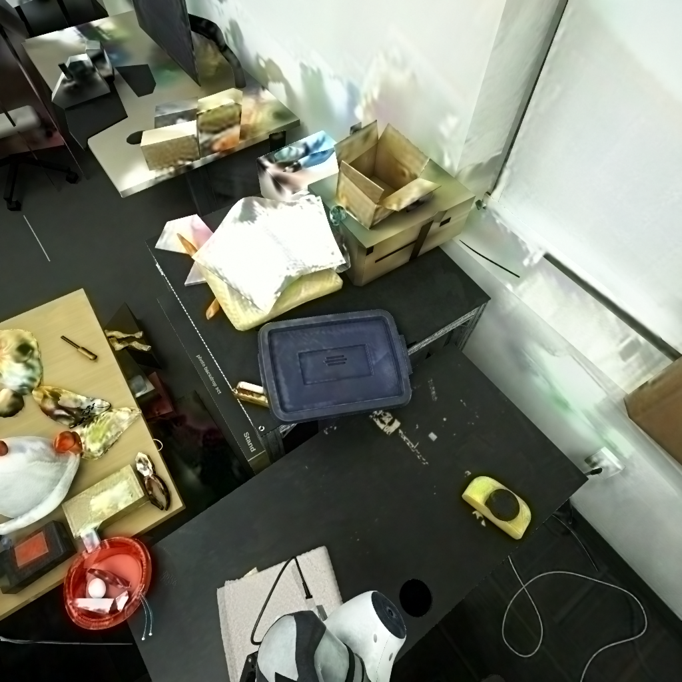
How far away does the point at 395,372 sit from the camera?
1.180m

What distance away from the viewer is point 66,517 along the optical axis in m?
0.987

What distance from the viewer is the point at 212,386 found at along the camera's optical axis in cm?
129.9

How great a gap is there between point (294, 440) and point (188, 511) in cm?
49.4

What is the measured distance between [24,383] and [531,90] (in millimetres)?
1578

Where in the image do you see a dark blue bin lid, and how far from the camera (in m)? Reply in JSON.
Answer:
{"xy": [292, 357], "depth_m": 1.130}

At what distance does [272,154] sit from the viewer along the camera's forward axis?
4.585ft

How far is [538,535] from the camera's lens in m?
1.741

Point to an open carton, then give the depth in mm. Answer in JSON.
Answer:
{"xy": [387, 171], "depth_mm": 1272}

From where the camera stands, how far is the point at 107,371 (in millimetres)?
1218

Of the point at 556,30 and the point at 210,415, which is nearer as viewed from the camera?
the point at 556,30

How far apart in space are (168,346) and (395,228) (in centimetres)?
137.7

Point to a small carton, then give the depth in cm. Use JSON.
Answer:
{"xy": [111, 493], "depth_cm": 101.4}

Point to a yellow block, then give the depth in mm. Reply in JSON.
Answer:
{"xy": [504, 502], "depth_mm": 1008}

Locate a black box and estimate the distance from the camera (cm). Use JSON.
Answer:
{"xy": [52, 539], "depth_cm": 96.1}

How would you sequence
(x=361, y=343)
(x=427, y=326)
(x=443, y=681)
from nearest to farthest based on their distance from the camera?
1. (x=361, y=343)
2. (x=427, y=326)
3. (x=443, y=681)

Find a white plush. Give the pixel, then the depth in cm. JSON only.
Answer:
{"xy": [23, 494], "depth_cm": 93.5}

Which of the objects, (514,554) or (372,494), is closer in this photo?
(372,494)

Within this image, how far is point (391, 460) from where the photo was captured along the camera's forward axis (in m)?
1.136

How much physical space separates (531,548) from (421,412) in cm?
94.7

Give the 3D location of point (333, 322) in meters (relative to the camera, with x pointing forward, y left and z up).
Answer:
(1.176, 0.020, 0.048)

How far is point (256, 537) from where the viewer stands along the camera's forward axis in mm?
1037

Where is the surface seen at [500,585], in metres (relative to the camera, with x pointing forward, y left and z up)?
(1.650, -0.590, -0.906)
